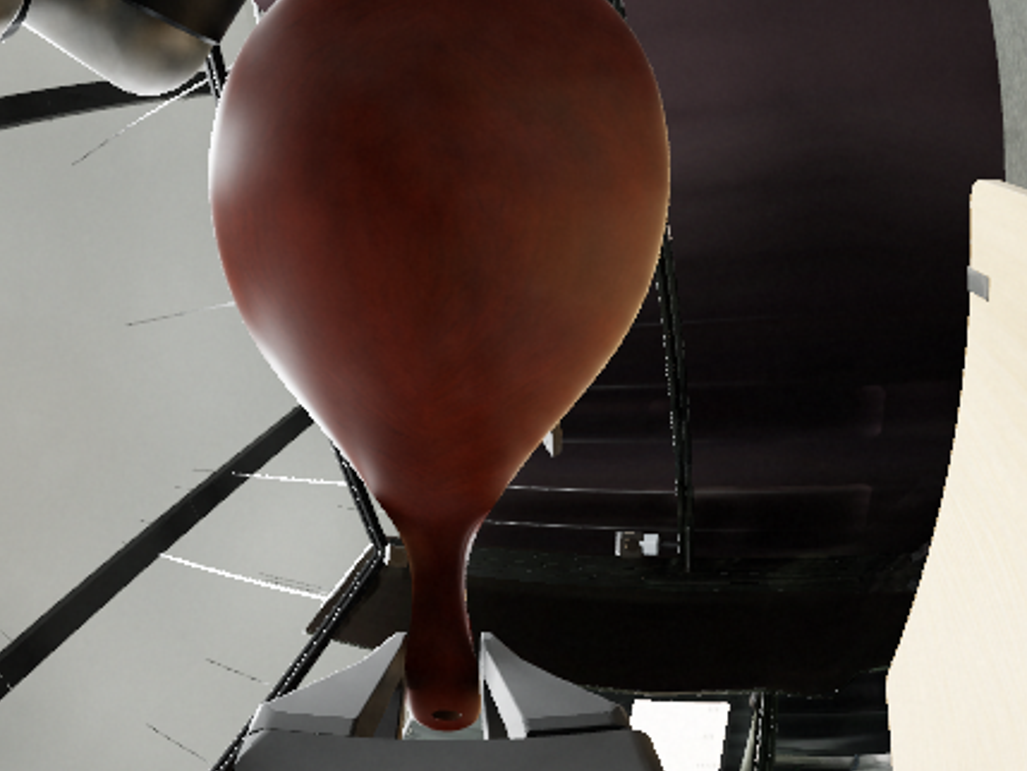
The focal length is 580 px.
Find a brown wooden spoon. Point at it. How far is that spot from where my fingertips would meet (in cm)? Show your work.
Where the fingertips would meet: pixel (443, 650), depth ≈ 16.1 cm
Brown wooden spoon: pixel (475, 156), depth ≈ 7.4 cm
Forward = object depth - fingertip depth = 7.4 - 16.1 = -8.7 cm
Right of the fingertips ≈ 0.5 cm
Down from the fingertips ≈ -11.3 cm
Straight-line distance = sqrt(forward^2 + right^2 + down^2) = sqrt((-8.7)^2 + 0.5^2 + (-11.3)^2) = 14.3 cm
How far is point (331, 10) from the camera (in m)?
0.070
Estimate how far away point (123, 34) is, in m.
0.268
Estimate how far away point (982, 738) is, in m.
0.238
